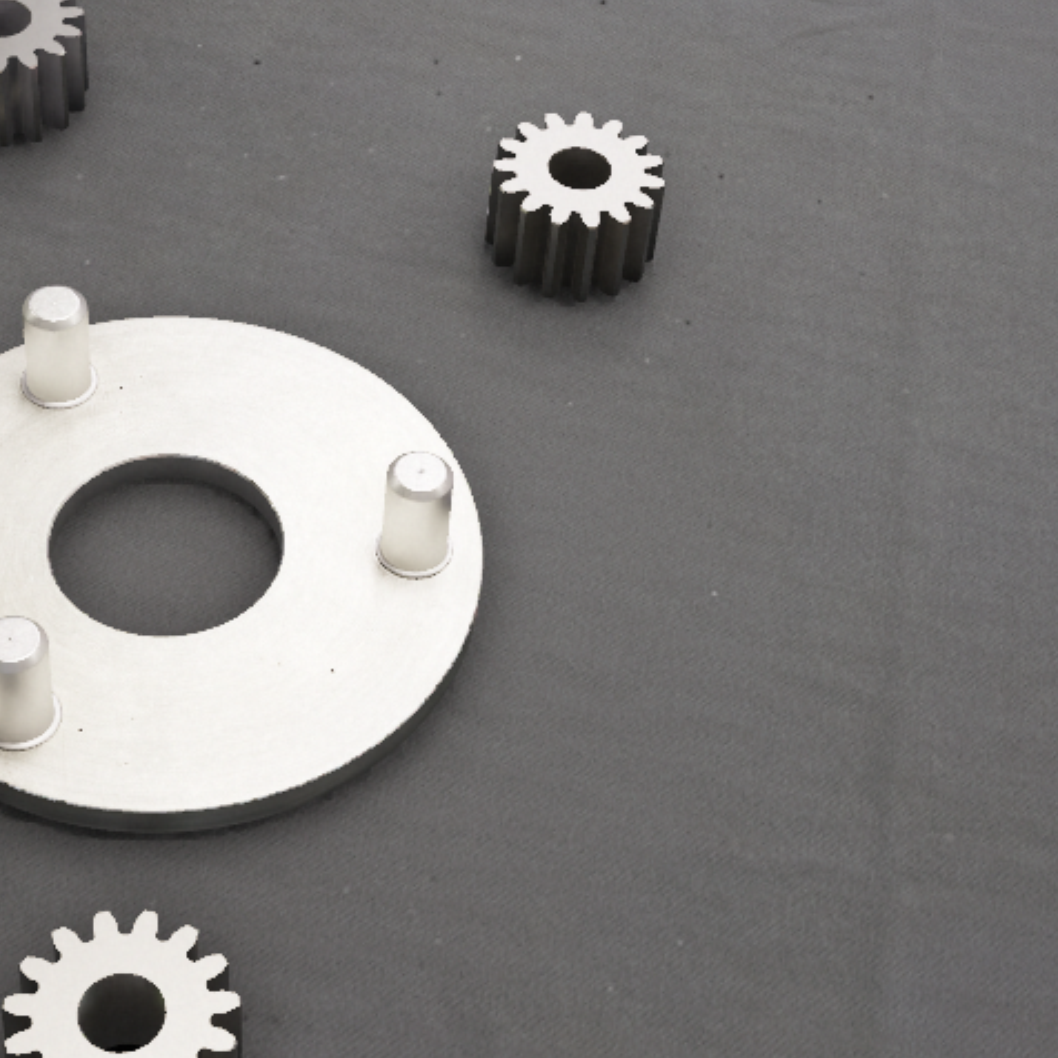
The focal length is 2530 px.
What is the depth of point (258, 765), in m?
0.509
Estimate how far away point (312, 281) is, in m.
0.619
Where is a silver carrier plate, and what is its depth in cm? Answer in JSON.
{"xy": [312, 656], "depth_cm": 52.9}
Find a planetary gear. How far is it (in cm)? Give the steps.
Position in the image: (116, 996)
Opposite edges: (4, 1039), (242, 1039)
Size in the image = 242 - 4 = 238 px
Real size ~ 4.2 cm
Distance = focal length * real size / size in the image = 2530 * 4.2 / 238 = 44.6 cm
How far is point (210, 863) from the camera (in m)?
0.502
